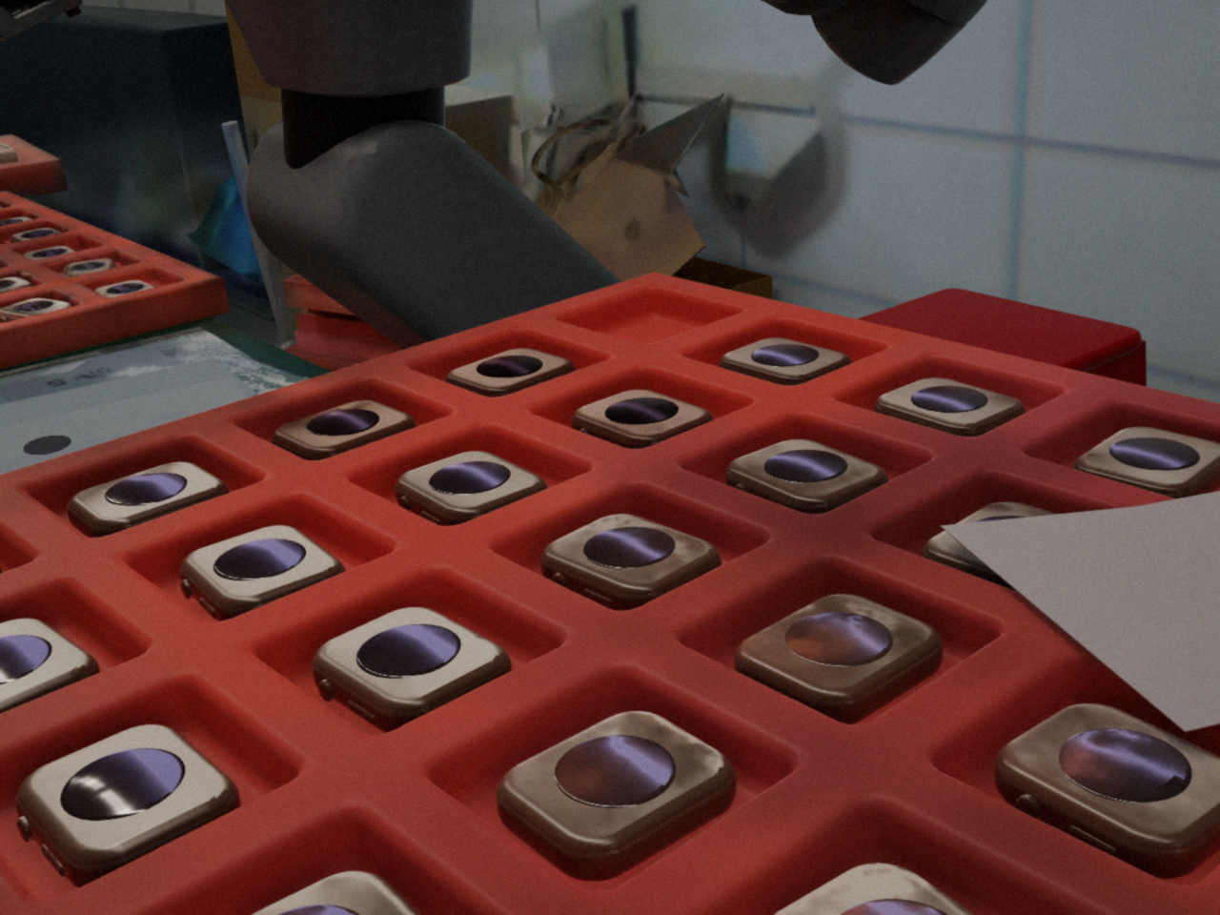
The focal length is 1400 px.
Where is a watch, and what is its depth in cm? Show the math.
Position in the image: (638, 806)
Edges: (525, 843), (711, 746)
Size in pixels = √((711 - 525)² + (843 - 746)²) = 210 px
Actual size ≈ 4.6 cm
Distance from the camera = focal length · actual size / size in pixels = 1400 · 4.6 / 210 = 30.7 cm
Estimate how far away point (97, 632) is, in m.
0.383
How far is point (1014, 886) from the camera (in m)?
0.259
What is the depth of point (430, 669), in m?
0.341
